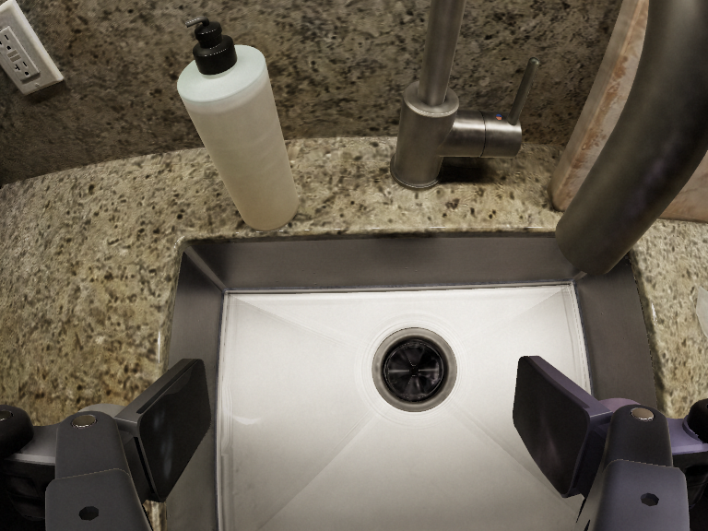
the black sink stopper @ (417, 356) distance from lens: 482 millimeters
the white soap bottle @ (227, 116) vs the spot at (298, 235) closest: the white soap bottle @ (227, 116)
the black sink stopper @ (417, 356) to the white soap bottle @ (227, 116) dist: 385 millimeters
the spot at (486, 10) depth (from camera): 244 millimeters
camera-to-spot at (112, 240) distance: 355 millimeters
nearest pick (the spot at (417, 488), the spot at (437, 293)): the spot at (417, 488)
the spot at (336, 371) camera depth: 460 millimeters
